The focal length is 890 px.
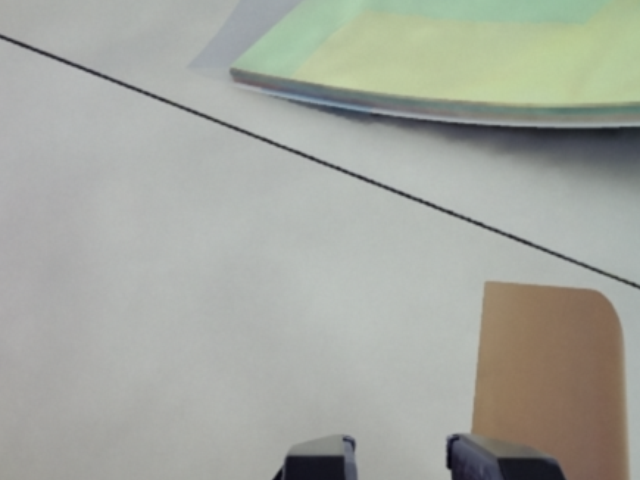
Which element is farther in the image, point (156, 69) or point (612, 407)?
point (156, 69)

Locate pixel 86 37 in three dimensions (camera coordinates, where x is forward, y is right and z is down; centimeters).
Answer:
(60.7, -15.9, -13.7)

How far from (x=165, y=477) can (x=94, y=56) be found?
327 mm

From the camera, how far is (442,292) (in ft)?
1.30

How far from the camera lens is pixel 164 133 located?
0.52 meters

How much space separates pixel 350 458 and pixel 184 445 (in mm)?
281

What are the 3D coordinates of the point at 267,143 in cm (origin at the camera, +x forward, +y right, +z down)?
(49.3, -2.9, -5.3)

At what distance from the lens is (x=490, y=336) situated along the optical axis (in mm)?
168

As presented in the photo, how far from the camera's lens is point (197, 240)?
45.0cm

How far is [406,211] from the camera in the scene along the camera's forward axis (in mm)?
437

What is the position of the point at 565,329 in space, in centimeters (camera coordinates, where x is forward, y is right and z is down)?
(16.7, 4.6, 1.7)

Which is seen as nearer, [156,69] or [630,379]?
[630,379]

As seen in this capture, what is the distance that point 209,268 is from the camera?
435mm

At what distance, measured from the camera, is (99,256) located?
45.5cm

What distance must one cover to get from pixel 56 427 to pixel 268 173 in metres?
0.17

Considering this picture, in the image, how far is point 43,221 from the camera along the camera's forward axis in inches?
18.99

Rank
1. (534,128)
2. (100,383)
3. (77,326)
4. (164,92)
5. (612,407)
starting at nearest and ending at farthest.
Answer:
(612,407) → (100,383) → (77,326) → (534,128) → (164,92)

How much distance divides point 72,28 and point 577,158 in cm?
36.4

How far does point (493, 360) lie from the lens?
0.16 metres

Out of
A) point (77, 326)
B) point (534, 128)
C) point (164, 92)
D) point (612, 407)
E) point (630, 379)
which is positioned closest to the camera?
point (612, 407)

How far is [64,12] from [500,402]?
0.56 metres

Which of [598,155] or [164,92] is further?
[164,92]

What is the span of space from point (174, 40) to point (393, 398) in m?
0.32
